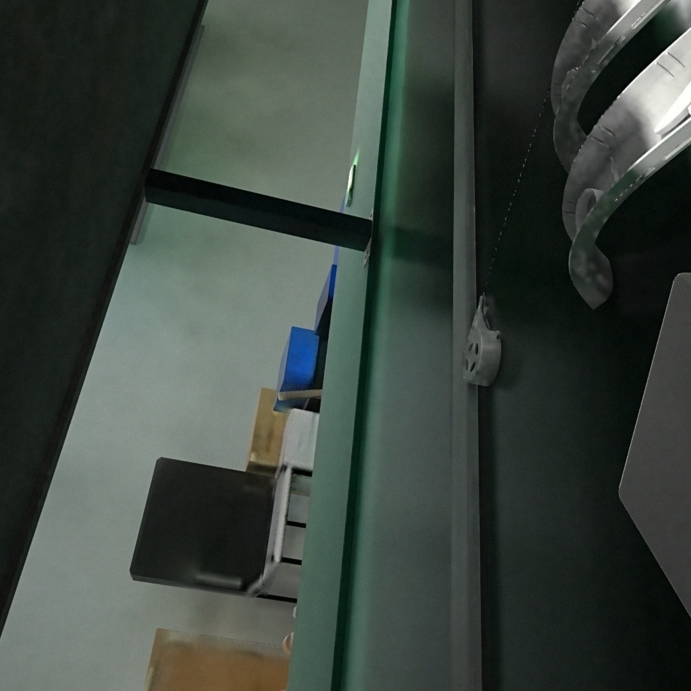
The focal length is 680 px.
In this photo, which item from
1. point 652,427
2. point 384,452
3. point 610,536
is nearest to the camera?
point 652,427

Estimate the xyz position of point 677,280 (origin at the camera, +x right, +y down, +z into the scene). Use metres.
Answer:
(0.030, -0.006, 0.063)

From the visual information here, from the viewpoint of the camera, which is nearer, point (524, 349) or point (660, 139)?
point (660, 139)

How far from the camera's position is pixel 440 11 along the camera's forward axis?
43.16 inches

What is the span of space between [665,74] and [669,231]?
3.08 inches

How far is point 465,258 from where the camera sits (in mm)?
657

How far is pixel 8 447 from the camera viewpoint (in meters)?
0.731

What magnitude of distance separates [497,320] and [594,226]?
0.750ft

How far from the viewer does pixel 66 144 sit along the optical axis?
0.723 metres

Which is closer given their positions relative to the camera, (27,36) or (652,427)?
(652,427)

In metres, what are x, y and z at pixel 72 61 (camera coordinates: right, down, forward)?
(-0.276, -0.287, 0.690)

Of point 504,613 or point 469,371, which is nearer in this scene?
point 504,613

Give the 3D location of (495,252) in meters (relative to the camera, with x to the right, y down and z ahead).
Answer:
(0.133, -0.082, 0.609)

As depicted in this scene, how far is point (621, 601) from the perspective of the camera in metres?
0.338

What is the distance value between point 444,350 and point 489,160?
0.639 feet

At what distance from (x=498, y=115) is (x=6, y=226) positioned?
47.6 centimetres

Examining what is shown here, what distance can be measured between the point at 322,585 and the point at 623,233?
783mm

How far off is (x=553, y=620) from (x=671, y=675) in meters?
0.103

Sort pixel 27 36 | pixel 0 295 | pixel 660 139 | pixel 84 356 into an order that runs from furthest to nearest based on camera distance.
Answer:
pixel 84 356
pixel 0 295
pixel 27 36
pixel 660 139

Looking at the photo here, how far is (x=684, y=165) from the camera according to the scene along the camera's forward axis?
0.363 meters

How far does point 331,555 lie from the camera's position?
1.008m

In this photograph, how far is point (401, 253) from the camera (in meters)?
1.013

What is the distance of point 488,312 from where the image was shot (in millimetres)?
601
